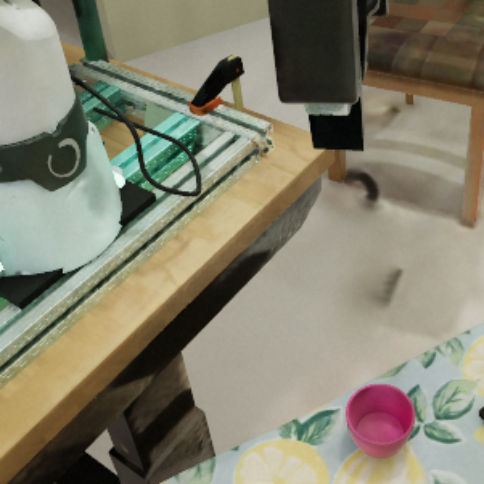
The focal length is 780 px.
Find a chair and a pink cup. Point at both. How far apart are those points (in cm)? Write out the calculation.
Chair: pixel (446, 32), depth ≈ 183.2 cm
Pink cup: pixel (373, 426), depth ≈ 68.5 cm
Difference in the image plane ≈ 58.2 cm
Depth difference = 183.2 − 68.5 = 114.7 cm
Distance = √(difference in the image plane² + depth difference²) = √(58.2² + 114.7²) = 128.6 cm
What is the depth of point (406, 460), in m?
0.661
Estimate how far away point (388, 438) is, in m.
0.676
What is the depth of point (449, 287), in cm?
180.0
